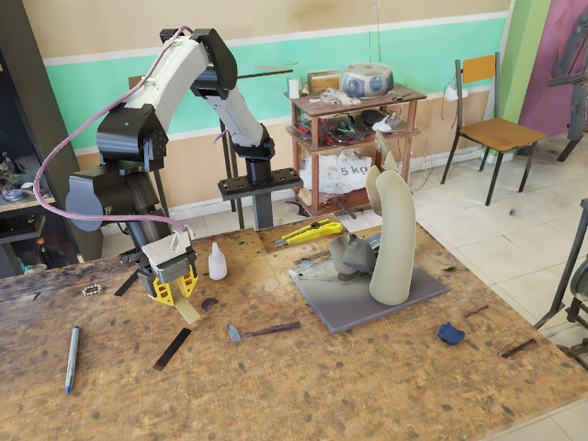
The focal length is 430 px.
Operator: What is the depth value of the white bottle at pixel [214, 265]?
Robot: 751 millimetres
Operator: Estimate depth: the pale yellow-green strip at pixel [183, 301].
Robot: 645 millimetres
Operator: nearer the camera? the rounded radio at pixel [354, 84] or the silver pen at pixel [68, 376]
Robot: the silver pen
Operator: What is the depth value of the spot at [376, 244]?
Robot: 792 millimetres
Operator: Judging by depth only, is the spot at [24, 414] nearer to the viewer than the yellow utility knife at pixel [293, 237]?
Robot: yes
